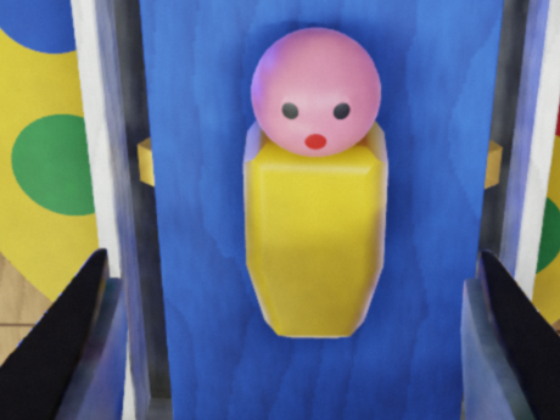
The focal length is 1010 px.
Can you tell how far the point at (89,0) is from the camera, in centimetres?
Roughly 12.8 centimetres
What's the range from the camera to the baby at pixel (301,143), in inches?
Roughly 4.7 inches
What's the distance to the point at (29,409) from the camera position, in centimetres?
Roughly 8.8 centimetres
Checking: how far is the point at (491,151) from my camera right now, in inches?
Roughly 5.4 inches
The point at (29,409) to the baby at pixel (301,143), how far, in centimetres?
Roughly 4.7 centimetres
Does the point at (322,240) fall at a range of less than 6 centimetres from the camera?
No
